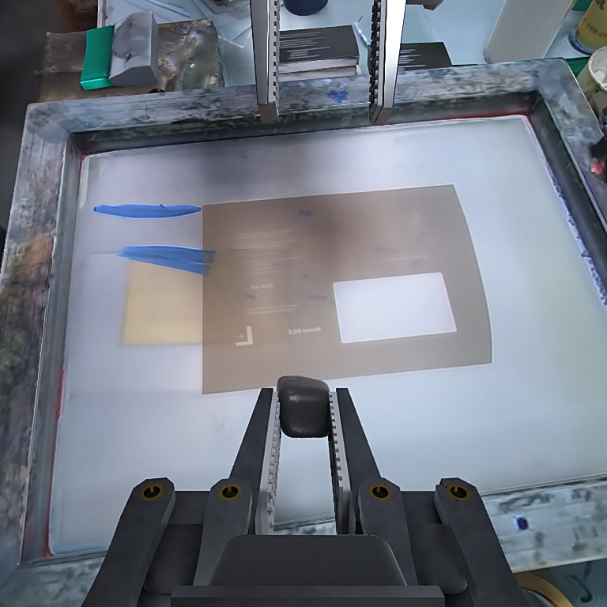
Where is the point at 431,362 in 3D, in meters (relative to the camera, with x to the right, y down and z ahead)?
(0.095, 0.044, 0.308)

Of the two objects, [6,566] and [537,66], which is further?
[537,66]

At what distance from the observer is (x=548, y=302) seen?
32.7 cm

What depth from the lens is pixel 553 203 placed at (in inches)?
14.26

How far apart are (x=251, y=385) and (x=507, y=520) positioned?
0.181 metres

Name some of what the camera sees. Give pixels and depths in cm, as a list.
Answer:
- green grey block [113,47]: 47.2 cm
- black block [296,406]: 15.9 cm

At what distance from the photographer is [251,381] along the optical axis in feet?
0.991

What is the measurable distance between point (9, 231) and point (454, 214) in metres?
0.358

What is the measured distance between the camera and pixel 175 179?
1.212 feet

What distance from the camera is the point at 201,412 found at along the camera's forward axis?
29.4 cm

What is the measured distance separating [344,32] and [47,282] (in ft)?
1.288

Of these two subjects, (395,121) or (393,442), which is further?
(395,121)

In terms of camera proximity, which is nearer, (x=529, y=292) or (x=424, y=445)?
(x=424, y=445)

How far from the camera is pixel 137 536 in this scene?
3.71 inches

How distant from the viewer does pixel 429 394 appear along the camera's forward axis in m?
0.299

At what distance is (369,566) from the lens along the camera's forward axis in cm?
4.9

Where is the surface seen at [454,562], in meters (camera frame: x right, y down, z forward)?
(0.039, 0.067, 0.107)

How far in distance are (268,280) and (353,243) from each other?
3.06 inches
